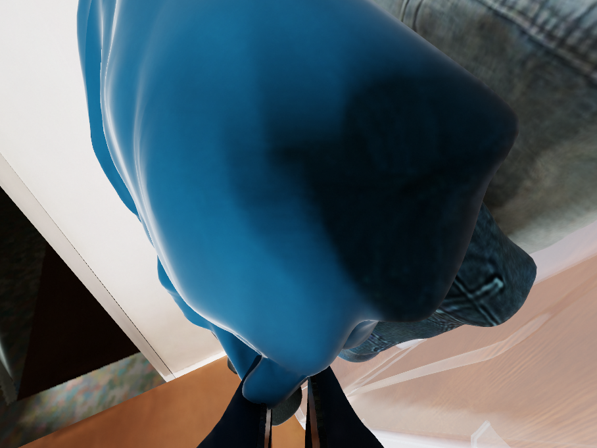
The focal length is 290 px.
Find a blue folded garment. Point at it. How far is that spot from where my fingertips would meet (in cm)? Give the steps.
Where the fingertips would meet: pixel (285, 369), depth ≈ 9.2 cm
Blue folded garment: pixel (301, 193), depth ≈ 3.3 cm
Forward = object depth − fingertip depth = 3.3 − 9.2 = -5.9 cm
Right of the fingertips ≈ -0.3 cm
Down from the fingertips ≈ -4.8 cm
Straight-line distance = √(forward² + right² + down²) = √((-5.9)² + (-0.3)² + (-4.8)²) = 7.6 cm
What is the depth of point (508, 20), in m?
0.094
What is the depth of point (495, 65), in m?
0.103
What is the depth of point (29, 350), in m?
0.653
